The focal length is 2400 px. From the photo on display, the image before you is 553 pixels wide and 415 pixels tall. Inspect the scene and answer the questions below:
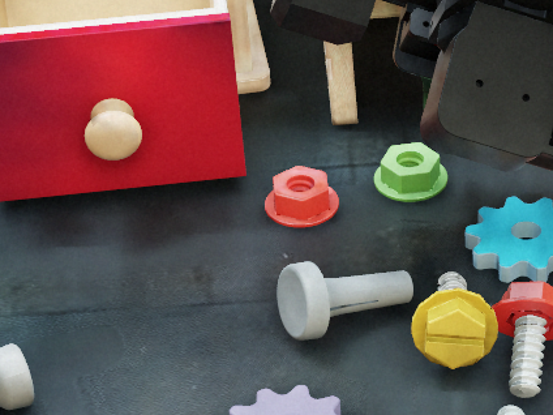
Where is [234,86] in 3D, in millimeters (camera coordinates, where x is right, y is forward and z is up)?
(-19, 1088, 55)

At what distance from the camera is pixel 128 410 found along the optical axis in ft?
3.291

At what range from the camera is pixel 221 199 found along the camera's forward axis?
111.9cm

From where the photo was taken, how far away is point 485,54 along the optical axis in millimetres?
967

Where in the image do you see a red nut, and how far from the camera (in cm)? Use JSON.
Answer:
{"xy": [298, 185], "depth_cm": 111.1}

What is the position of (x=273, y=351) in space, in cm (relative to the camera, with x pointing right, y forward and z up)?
(-0.1, 102.8, -6.2)

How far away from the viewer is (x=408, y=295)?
1040mm

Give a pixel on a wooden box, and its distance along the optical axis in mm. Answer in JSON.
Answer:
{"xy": [71, 26], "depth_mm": 1069}

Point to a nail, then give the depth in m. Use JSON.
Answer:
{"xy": [303, 282], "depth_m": 1.012}

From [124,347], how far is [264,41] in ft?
0.808

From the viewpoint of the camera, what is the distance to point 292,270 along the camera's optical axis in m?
1.019

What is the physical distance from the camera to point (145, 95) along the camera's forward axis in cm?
108.6

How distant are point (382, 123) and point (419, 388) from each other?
19.6 cm

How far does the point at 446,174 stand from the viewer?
1.119m

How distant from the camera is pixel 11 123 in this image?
1.089 metres

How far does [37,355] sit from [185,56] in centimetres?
15.0

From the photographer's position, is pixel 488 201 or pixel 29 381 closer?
pixel 29 381

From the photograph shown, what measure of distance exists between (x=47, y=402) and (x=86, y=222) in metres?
0.125
